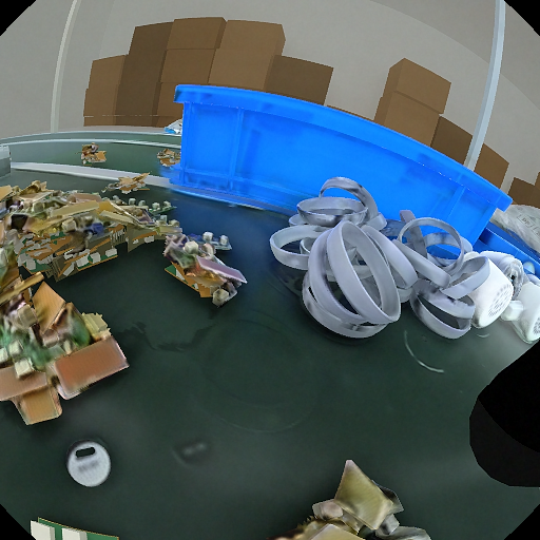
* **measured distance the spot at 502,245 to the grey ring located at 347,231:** 303 mm
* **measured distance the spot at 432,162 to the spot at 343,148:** 96 mm
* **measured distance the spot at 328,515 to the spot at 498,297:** 210 mm
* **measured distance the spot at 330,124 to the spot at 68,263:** 238 mm
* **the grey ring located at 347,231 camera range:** 142 mm
